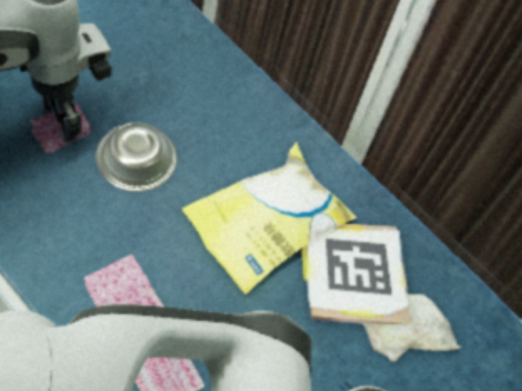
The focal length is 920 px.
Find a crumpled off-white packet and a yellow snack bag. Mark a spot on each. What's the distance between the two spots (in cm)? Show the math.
Crumpled off-white packet: pixel (424, 309), depth ≈ 146.7 cm
Yellow snack bag: pixel (245, 248), depth ≈ 148.2 cm
Gap across the image ≈ 30.3 cm
Depth gap = 148.2 − 146.7 = 1.5 cm
Total distance = √(gap across the image² + depth gap²) = √(30.3² + 1.5²) = 30.3 cm
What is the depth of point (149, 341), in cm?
76.6
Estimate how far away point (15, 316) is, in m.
0.992
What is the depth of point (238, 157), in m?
1.596
